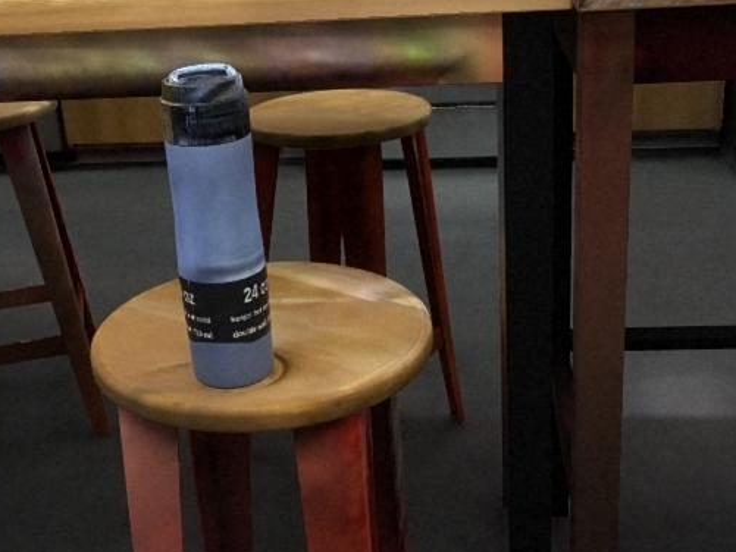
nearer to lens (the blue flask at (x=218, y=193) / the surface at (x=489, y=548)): the blue flask at (x=218, y=193)
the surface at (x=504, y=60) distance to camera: 102.3 centimeters
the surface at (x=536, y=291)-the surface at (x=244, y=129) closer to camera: the surface at (x=244, y=129)
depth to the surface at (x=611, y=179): 103.3 centimeters
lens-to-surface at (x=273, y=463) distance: 202.8 centimeters
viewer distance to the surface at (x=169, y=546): 97.9 centimeters
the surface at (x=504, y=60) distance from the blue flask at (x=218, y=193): 35.8 centimeters
